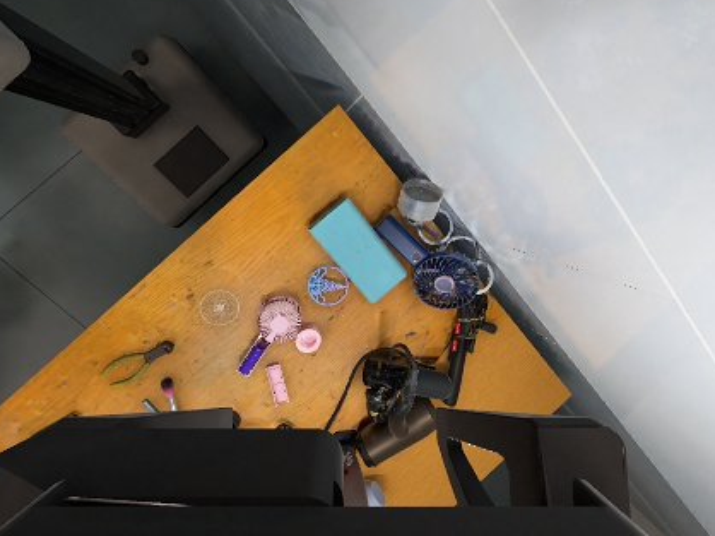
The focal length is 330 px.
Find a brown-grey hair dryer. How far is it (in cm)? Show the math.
Location: (384, 444)
Opposite edges: (369, 467), (423, 397)
Size in pixels = √((423 - 369)² + (467 - 397)²) = 88 px
Real size ≈ 14.7 cm
Distance = focal length × real size / size in pixels = 330 × 14.7 / 88 = 55.1 cm
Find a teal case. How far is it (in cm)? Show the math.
Location: (363, 266)
Opposite edges: (327, 212), (391, 289)
Size in pixels = √((391 - 327)² + (289 - 212)²) = 100 px
Real size ≈ 16.9 cm
Distance = focal length × real size / size in pixels = 330 × 16.9 / 100 = 55.8 cm
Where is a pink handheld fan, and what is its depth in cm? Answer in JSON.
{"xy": [281, 319], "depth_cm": 51.6}
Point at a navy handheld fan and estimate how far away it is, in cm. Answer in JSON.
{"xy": [431, 281], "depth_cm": 56.2}
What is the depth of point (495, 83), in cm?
25.8
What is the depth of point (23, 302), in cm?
127.9
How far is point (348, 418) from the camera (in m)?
0.608
